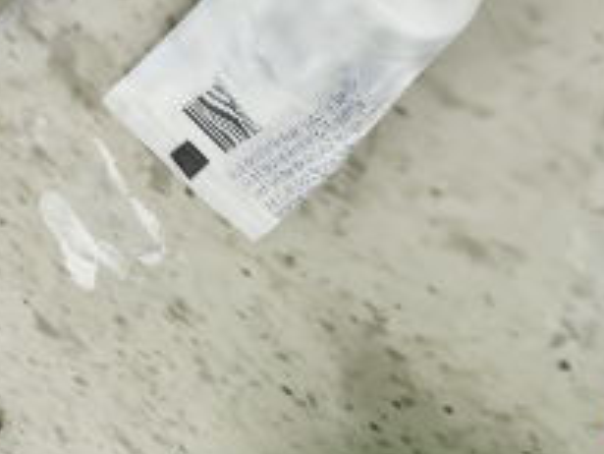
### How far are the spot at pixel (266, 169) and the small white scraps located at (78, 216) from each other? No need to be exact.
0.06 m

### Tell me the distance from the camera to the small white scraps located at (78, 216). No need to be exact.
0.27 m

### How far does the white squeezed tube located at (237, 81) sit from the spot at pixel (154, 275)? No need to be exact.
0.07 m

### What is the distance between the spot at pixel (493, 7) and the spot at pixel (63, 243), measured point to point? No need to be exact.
0.11 m

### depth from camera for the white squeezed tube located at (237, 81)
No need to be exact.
0.21 m

